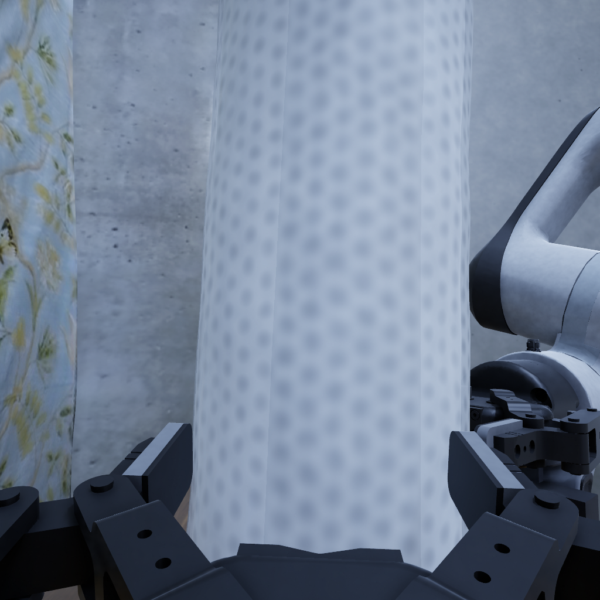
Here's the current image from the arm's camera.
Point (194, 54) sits 94.1 cm from the camera.
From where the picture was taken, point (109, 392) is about 84.4 cm away.
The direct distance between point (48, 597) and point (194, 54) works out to 97.6 cm.
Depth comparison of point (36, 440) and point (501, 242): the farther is point (36, 440).
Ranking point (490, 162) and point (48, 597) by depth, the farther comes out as point (490, 162).
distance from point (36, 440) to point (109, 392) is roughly 24.3 cm
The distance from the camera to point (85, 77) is 92.6 cm.
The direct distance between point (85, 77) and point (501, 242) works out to 92.8 cm.
